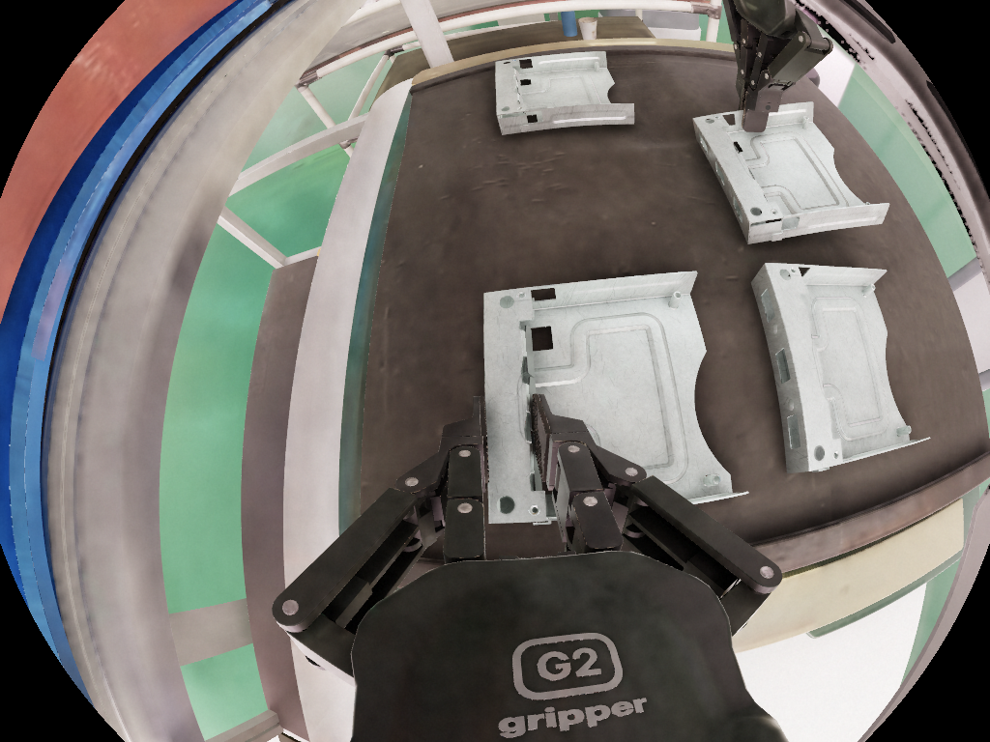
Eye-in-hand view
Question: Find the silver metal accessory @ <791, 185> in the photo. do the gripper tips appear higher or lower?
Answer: Lower

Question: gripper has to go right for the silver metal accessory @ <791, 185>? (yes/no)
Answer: Yes

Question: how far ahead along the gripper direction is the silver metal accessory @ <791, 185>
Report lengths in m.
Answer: ~0.05 metres

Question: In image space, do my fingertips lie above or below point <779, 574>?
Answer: Above

